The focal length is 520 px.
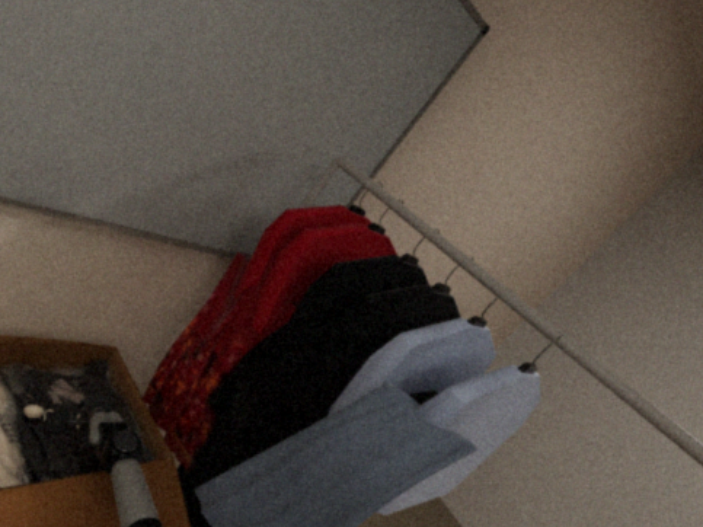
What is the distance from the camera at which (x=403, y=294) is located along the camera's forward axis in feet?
3.508

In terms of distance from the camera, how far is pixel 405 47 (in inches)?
54.79

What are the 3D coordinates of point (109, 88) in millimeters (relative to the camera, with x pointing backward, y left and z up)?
(-903, 470, 338)

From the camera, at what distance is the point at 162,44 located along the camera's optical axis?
92.4 cm

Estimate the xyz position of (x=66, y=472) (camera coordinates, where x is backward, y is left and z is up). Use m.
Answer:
(-0.988, 0.605, -0.442)

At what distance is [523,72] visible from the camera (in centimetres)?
186.2

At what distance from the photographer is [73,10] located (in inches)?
30.47

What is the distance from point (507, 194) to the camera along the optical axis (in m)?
2.420

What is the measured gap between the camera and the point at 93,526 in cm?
93.8

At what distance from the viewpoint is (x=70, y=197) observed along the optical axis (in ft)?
3.248

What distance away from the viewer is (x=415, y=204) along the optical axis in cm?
198.4

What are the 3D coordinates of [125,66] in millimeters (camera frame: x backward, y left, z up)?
(-899, 435, 376)
